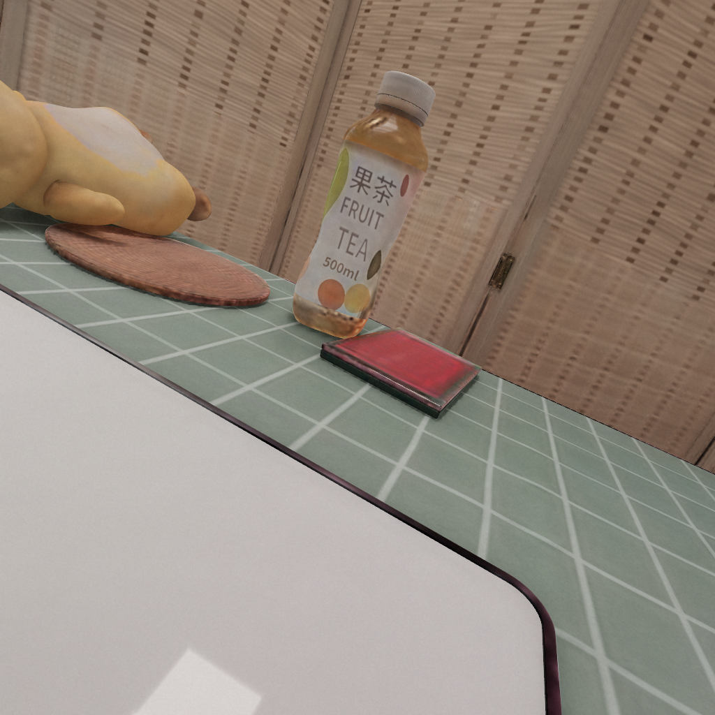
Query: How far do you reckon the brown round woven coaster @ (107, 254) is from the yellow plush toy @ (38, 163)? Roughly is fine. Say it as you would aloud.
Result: three inches
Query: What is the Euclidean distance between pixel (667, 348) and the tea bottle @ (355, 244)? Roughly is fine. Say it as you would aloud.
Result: twenty-six inches
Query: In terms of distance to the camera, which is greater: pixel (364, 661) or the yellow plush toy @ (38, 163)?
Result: the yellow plush toy @ (38, 163)
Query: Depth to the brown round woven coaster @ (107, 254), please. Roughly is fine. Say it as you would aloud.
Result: twelve inches
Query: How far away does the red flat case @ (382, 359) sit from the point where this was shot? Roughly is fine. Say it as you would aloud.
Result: twelve inches
